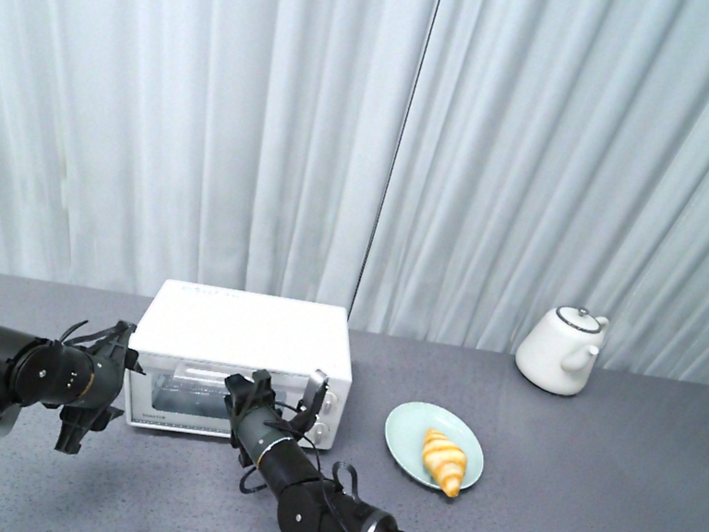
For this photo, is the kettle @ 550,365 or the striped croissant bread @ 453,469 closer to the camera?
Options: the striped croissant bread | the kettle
the striped croissant bread
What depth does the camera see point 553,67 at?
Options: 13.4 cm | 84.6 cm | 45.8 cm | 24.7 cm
84.6 cm
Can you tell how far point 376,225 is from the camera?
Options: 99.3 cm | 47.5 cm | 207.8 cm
99.3 cm
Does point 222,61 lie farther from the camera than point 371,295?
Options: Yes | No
No
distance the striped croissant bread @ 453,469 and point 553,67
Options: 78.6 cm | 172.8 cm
78.6 cm
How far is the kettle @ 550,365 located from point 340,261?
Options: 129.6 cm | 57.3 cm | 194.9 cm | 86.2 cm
57.3 cm
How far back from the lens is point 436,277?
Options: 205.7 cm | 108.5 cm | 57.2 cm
108.5 cm
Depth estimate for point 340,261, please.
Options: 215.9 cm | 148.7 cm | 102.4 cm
102.4 cm
